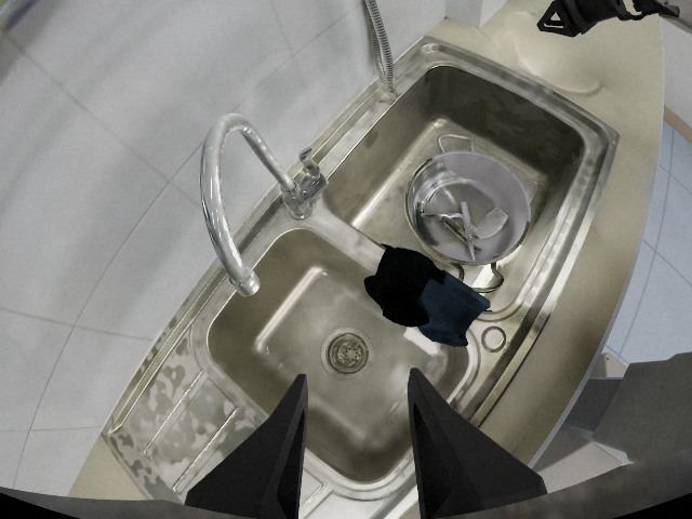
[request] In the wrist view, how should the gripper be shifted to sit in line with the chrome tap spout at (212, 213)?
[reply] 111 mm to the left; 24 mm up
[request] In the wrist view, how should the gripper be shifted to sit in line with the spot at (203, 147)?
[reply] 125 mm to the left; 73 mm up
[request] What lateral correction lines the TCP up with the chrome tap at (290, 199)?
[reply] 93 mm to the left
[request] Side of the black cloth at (397, 267) with respect to the end effector: left or right?
[reply] right
[request] If the hand keeps moving straight where it points, how far until the fingertips are level with the dark blue cloth at (462, 309)?
[reply] roughly 261 mm
[request] how far in front of the tool tip is the spot at (268, 403), along the approach
[reply] roughly 231 mm
[request] Find the left/right offset of the dark blue cloth at (462, 309) relative to the tips of the gripper.
[reply] 161 mm to the right
[request] how far to strafe and how far to raise or lower to aim at the spot at (239, 423)
[reply] 177 mm to the left; 346 mm down
